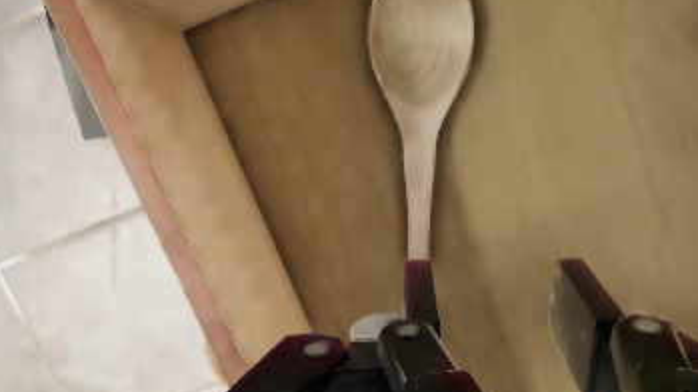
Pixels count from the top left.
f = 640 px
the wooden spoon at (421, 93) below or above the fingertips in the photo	above
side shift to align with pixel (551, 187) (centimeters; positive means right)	7
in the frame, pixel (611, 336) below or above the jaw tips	below
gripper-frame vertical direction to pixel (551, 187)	down
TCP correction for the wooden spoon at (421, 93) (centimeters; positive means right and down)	(-1, -2)
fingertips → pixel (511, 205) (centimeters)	21
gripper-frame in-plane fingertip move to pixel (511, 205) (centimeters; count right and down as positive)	(5, 4)
